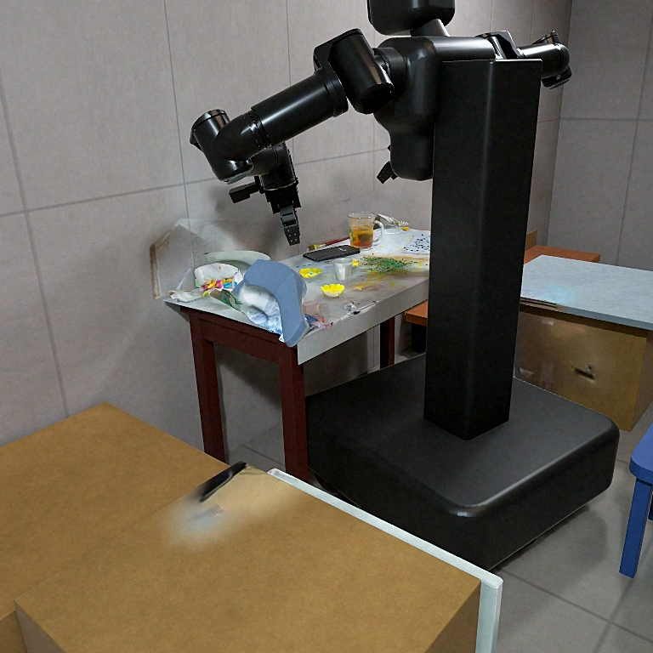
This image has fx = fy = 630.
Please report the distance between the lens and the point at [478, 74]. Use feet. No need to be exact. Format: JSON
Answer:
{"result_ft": 4}
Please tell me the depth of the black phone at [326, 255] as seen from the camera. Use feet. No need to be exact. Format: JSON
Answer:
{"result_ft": 6}
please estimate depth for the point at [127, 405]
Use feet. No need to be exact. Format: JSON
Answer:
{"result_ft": 5}
